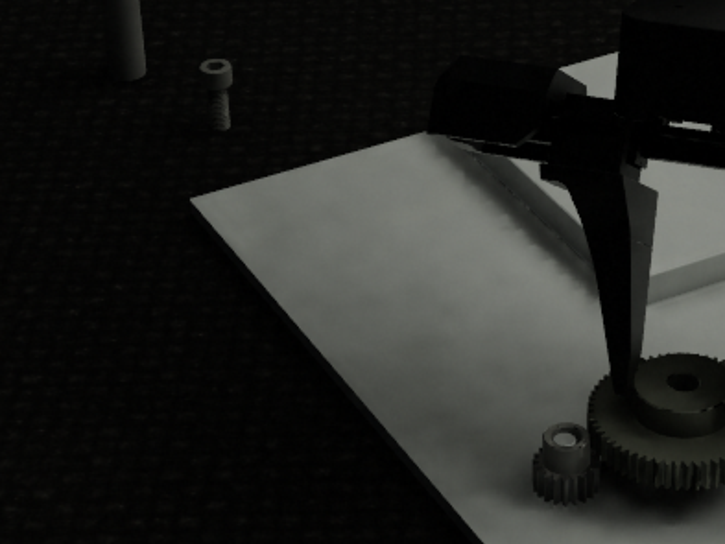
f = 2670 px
Of the surface at 4,425 and the small grey bolt located at 214,83, the one nearer the lens is the surface at 4,425.
The grey peg located at 115,4 is at a depth of 44 in.
Seen from the camera, of the small grey gear located at 556,465 and the surface at 137,117 the further one is the surface at 137,117.
From where the picture was taken, the surface at 419,338 is about 38 in away.
By my estimate, the surface at 487,412 is 36 in from the camera.
The surface at 718,358 appears at a camera distance of 37 in.
The depth of the surface at 705,216 is 39 in.
Straight-line distance, the surface at 419,338 to the grey peg located at 115,4: 10 in.
